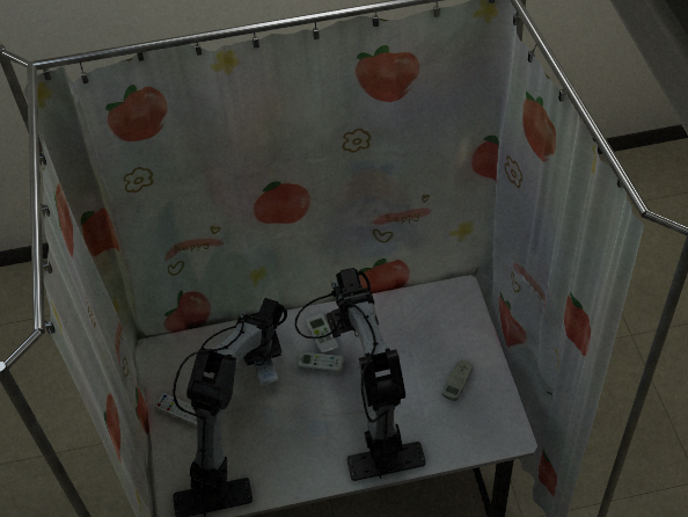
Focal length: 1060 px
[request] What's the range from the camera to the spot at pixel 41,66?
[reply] That's 2.27m.
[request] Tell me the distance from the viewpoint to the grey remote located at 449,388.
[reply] Roughly 2.88m from the viewpoint.
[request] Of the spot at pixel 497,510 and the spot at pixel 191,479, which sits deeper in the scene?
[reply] I'd go with the spot at pixel 497,510.
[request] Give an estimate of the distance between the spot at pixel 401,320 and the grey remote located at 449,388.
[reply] Best guess: 0.27m.
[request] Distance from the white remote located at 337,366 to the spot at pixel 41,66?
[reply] I get 1.16m.
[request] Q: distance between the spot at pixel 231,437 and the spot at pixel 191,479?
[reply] ~0.21m
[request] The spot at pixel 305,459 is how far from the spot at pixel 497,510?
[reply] Approximately 0.67m.
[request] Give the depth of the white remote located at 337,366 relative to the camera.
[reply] Roughly 2.93m.
